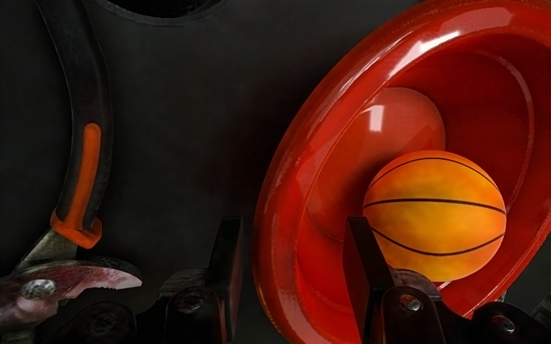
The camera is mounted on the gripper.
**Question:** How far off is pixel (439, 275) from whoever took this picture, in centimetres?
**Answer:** 15.1 centimetres

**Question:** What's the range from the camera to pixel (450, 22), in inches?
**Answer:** 4.3 inches

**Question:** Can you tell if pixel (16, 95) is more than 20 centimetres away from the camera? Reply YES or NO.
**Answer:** NO

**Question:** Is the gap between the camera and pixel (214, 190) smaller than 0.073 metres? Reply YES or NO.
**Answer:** NO

